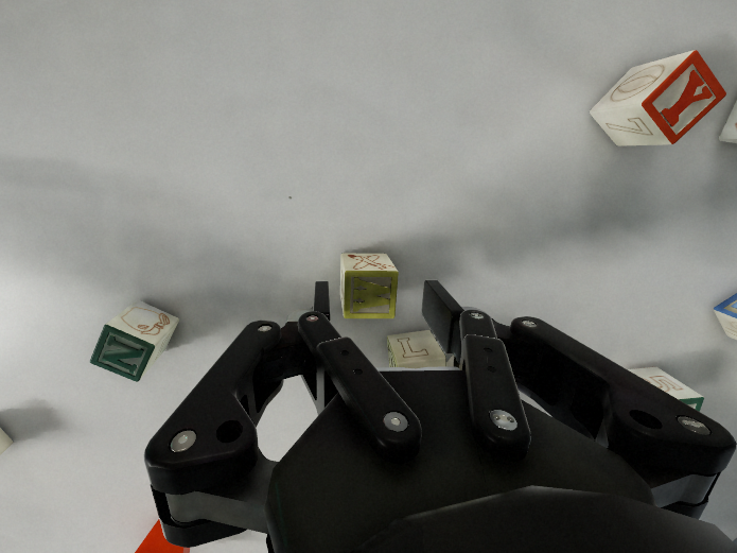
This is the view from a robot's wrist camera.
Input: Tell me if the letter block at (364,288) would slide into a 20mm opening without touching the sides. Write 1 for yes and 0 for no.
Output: 0
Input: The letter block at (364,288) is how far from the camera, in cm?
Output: 16.6cm
